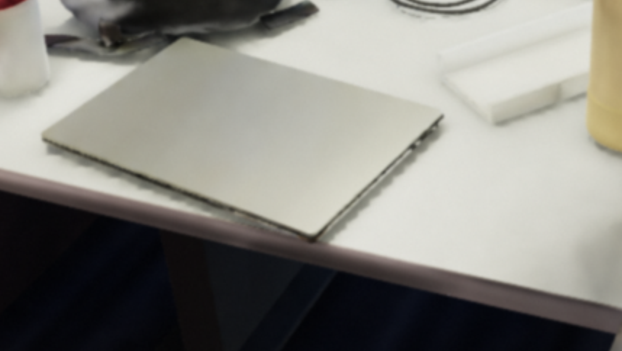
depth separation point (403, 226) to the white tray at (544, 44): 0.2 m
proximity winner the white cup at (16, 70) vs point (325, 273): the white cup at (16, 70)
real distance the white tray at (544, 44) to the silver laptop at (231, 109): 0.3 m
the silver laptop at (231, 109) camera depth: 1.2 m
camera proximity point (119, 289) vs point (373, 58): point (373, 58)
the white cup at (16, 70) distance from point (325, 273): 1.0 m
